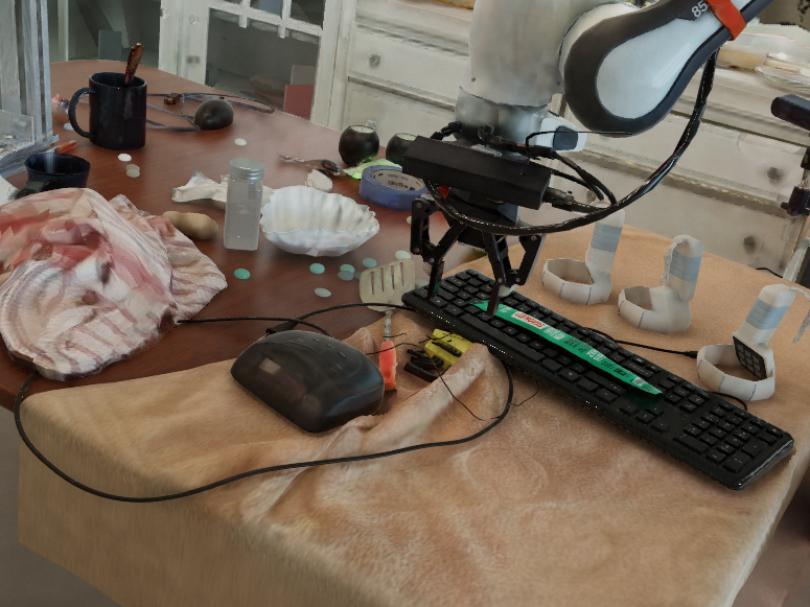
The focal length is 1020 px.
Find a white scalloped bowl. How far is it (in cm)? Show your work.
Location: (287, 224)
Edge pixels: (261, 212), (376, 233)
Size in pixels = √((376 - 261)² + (233 - 212)²) = 117 px
Real size ≈ 15.1 cm
Depth = focal length · real size / size in pixels = 1020 · 15.1 / 117 = 131.6 cm
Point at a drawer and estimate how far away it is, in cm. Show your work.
Location: (442, 69)
Edge pixels: (396, 89), (410, 36)
Size in pixels = √((410 - 396)² + (89 - 36)²) = 55 px
Real size ≈ 14.9 cm
Depth = focal length · real size / size in pixels = 1020 · 14.9 / 55 = 276.3 cm
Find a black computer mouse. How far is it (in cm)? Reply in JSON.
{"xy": [221, 107], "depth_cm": 174.1}
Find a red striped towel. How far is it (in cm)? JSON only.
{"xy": [52, 294], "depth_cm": 102.9}
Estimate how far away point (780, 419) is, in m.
1.14
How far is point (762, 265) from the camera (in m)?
2.65
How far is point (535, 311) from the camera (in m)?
1.20
